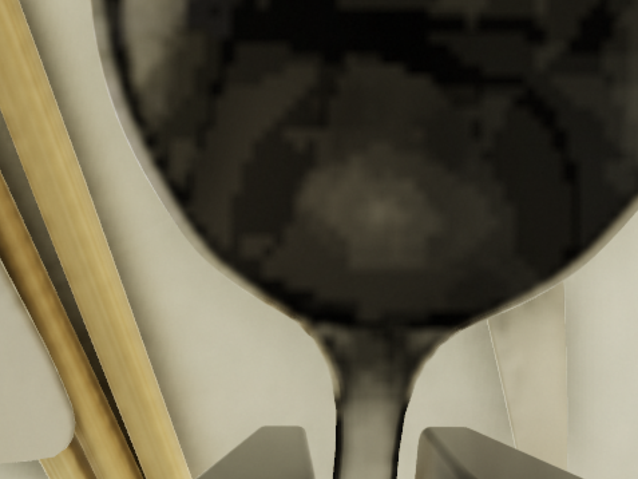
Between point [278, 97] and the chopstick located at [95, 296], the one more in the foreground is point [278, 97].
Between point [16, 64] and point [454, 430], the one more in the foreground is point [454, 430].
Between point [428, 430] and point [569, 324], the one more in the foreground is point [428, 430].
